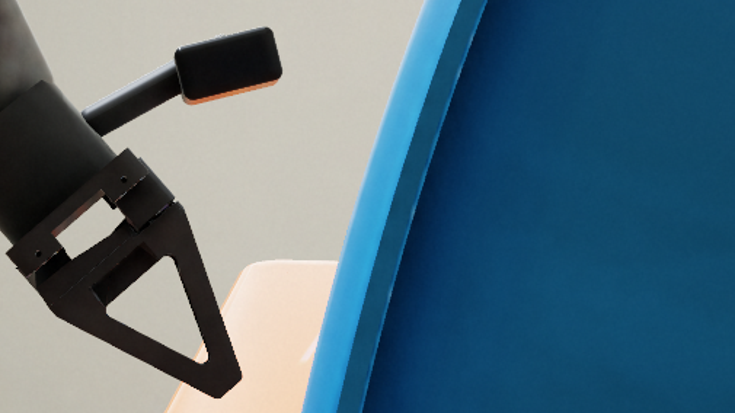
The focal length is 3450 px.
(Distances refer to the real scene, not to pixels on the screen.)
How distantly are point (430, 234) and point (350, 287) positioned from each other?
0.02m

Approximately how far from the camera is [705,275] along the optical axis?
0.67 meters

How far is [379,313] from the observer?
0.67m

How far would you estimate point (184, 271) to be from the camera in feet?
4.60

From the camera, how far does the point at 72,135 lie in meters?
1.40

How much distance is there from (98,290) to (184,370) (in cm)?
4.9

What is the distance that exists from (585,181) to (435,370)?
4.9cm

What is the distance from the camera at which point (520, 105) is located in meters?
0.69

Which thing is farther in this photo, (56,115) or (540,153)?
(56,115)

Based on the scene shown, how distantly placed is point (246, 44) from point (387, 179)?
737 mm

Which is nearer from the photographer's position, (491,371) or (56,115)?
(491,371)

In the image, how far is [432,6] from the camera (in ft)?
2.26

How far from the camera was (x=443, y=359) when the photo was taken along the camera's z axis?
691mm

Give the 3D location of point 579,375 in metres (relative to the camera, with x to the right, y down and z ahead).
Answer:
(0.042, 0.033, 0.677)

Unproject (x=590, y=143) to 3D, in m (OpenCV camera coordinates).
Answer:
(0.044, -0.013, 0.685)

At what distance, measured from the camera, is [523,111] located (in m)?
0.69

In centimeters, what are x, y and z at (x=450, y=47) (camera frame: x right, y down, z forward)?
(1.6, -3.1, 67.6)

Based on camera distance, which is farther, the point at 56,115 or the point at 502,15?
the point at 56,115

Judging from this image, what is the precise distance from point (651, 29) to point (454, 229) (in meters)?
0.06

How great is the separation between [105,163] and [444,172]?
28.46 inches

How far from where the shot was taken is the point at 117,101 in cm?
142.1
